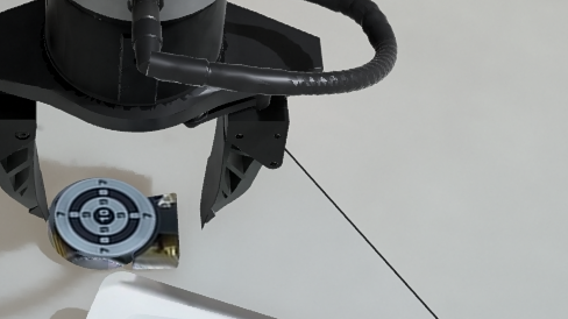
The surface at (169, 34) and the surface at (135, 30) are 4.0 centimeters apart.
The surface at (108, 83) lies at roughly 72.1 centimeters from the camera.
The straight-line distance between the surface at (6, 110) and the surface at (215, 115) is 8.2 centimeters.
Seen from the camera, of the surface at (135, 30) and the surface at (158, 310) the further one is the surface at (158, 310).
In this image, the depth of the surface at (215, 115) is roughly 76.1 centimeters.
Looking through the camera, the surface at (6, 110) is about 75.7 centimeters away.
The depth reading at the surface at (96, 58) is 71.3 centimeters.
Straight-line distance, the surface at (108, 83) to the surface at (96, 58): 1.3 centimeters.
